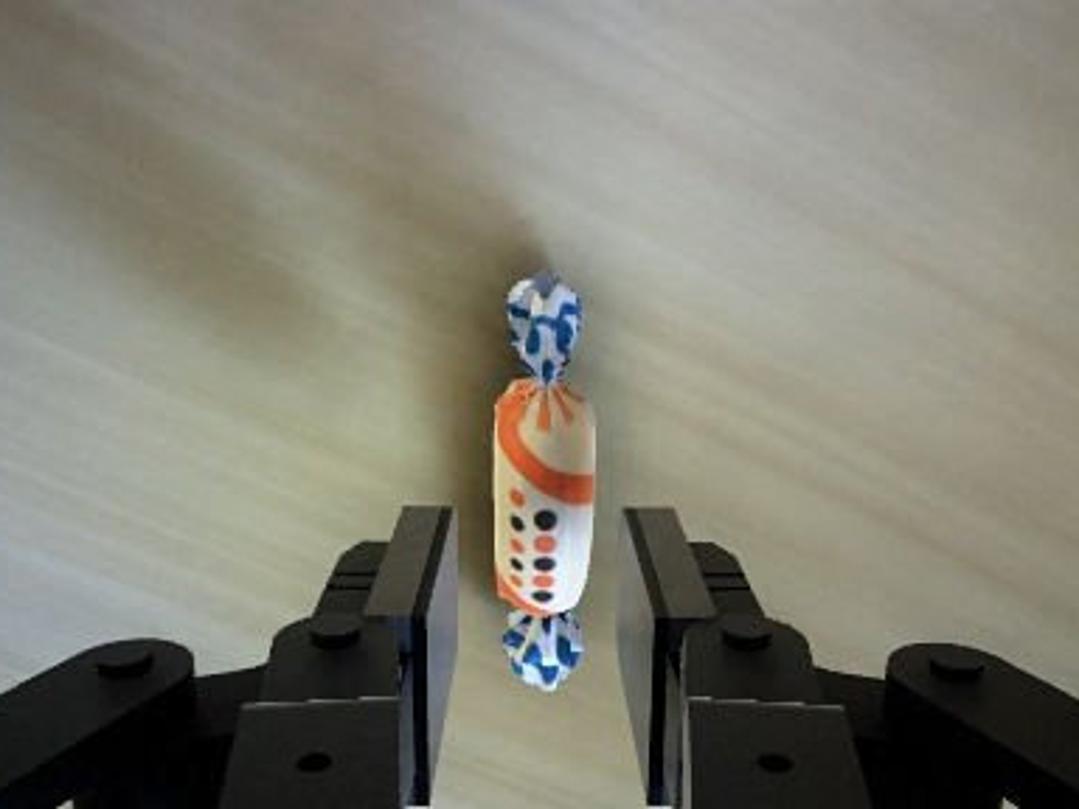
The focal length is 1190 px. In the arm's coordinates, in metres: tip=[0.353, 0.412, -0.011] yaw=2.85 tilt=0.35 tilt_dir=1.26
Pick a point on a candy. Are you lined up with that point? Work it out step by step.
Candy: pixel (538, 316)
Spot straight below the gripper: (538, 527)
Gap right in the picture ~ -0.001 m
Gap up in the picture ~ 0.030 m
Picture right, in the arm's axes = (cos(yaw), sin(yaw)) = (cos(2.85), sin(2.85)) = (-0.958, 0.287)
Picture up, in the arm's axes = (-sin(yaw), cos(yaw)) = (-0.287, -0.958)
Move = gap right * picture right + gap up * picture up = -0.001 * (-0.958, 0.287) + 0.030 * (-0.287, -0.958) = (-0.008, -0.029) m
New position = tip + move = (0.353, 0.412) + (-0.008, -0.029) = (0.345, 0.383) m
Distance to move = sqrt((-0.008)**2 + (-0.029)**2) = 0.030 m
Lined up (within 0.02 m)? 0.030 >= 0.02, so no
